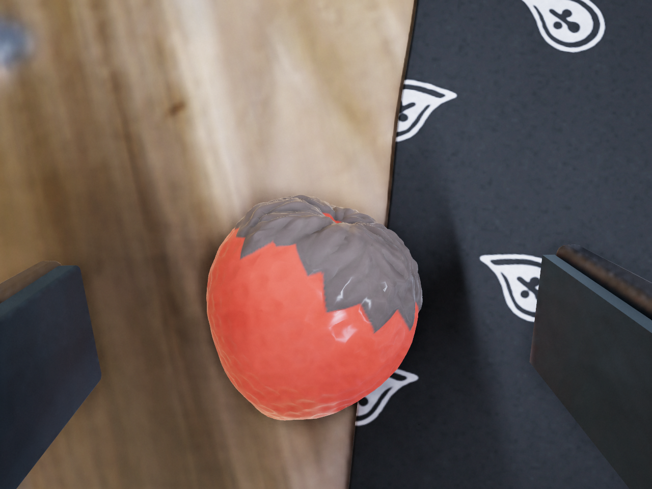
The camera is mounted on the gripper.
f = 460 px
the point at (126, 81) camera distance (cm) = 11.5
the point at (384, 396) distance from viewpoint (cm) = 10.8
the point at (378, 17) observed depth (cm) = 11.5
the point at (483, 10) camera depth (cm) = 11.3
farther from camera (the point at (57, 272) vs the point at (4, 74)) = point at (4, 74)
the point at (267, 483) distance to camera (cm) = 11.0
